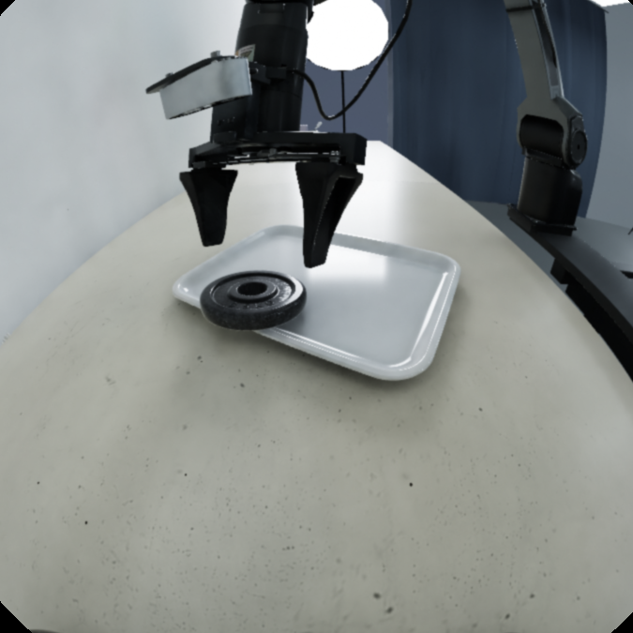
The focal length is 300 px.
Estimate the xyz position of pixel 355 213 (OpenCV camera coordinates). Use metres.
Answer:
(0.065, -0.170, 0.472)

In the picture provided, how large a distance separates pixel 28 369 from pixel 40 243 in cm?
22.3

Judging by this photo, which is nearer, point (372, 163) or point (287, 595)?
point (287, 595)

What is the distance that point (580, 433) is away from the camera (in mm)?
137

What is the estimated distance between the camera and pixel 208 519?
0.412ft

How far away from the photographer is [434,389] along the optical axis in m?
0.187

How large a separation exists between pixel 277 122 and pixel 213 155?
0.267ft

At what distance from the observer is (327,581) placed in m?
0.100

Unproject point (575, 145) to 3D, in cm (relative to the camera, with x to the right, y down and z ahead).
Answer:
(32.6, -21.3, 23.2)

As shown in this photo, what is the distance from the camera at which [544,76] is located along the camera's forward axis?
0.655 ft

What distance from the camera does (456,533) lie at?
11.1cm

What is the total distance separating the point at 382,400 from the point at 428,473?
5.7 cm

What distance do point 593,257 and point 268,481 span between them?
0.441 meters

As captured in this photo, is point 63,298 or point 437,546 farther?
point 63,298

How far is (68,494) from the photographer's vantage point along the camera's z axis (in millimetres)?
122

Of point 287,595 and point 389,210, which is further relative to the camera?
point 389,210

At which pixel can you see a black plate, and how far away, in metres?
(253,301), 0.234 metres

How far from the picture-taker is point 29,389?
18.8cm
